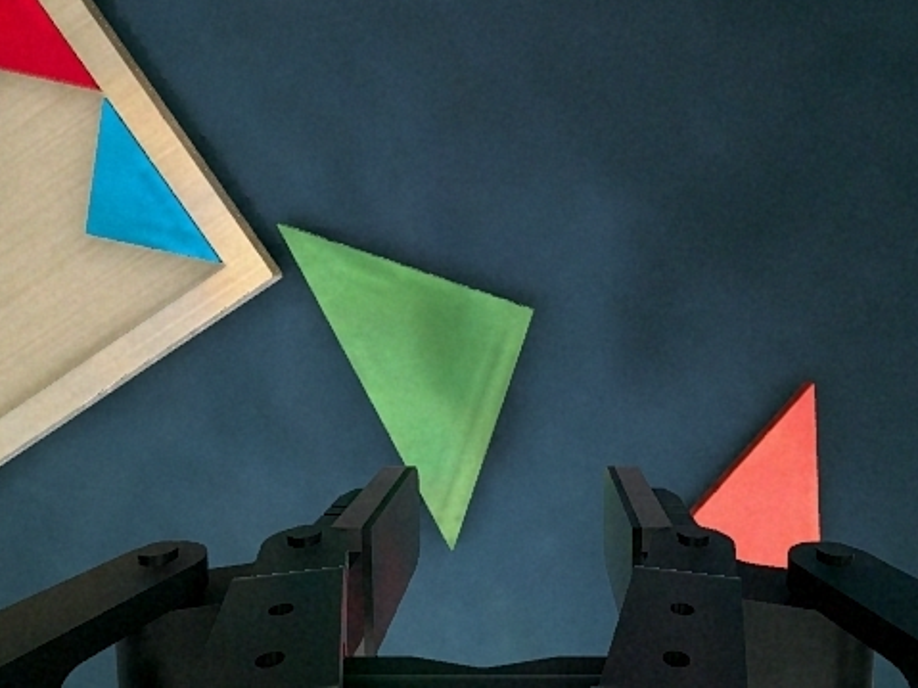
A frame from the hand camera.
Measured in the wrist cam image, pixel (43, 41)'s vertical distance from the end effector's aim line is 108 millimeters up.
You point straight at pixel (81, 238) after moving 114 millimeters to the left and 60 millimeters up.
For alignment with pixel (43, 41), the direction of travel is left.
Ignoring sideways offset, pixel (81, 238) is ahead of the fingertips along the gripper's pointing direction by 40 millimeters.
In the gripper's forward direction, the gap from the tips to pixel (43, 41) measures 35 millimeters.
